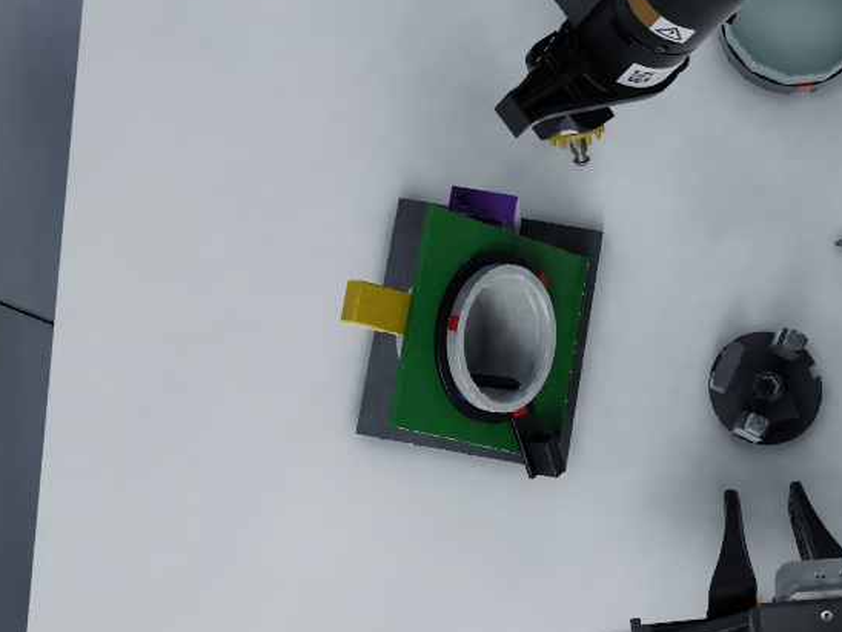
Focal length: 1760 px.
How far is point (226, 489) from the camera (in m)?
1.042
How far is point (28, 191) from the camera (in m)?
1.365
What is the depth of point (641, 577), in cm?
101.3
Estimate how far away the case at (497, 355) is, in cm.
93.3
